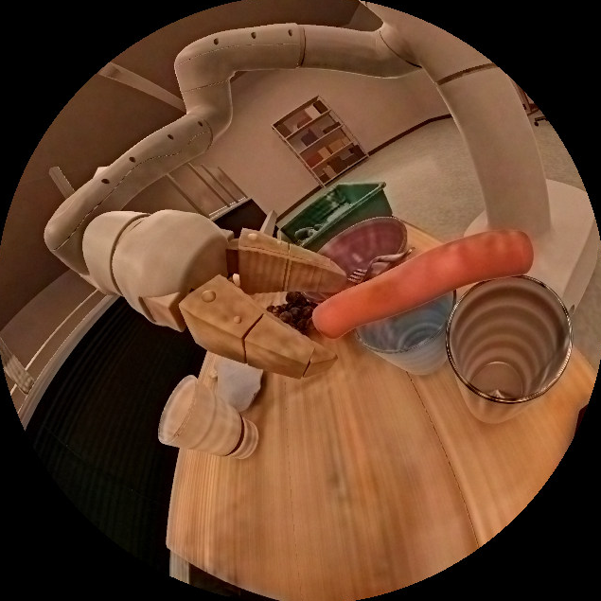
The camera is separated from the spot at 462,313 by 93 millimeters.
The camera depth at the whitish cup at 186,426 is 158 millimeters.
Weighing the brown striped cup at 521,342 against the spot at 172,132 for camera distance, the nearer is the brown striped cup at 521,342.
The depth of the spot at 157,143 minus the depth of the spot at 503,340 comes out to 86 millimeters.
